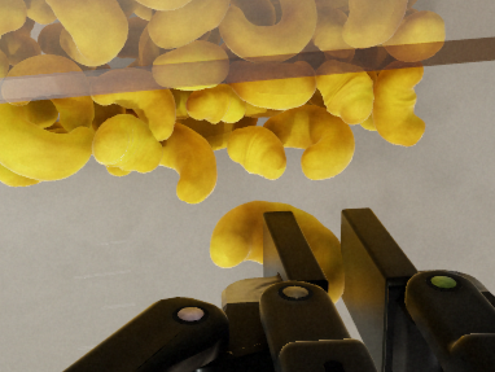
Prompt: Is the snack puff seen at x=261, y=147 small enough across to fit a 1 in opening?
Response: Yes

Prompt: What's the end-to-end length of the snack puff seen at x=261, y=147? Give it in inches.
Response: About 0.8 in

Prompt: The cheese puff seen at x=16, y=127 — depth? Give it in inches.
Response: About 8.2 in

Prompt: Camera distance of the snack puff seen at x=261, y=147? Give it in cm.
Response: About 23.1 cm

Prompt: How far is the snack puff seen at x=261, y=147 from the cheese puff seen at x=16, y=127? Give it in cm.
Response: About 7.6 cm

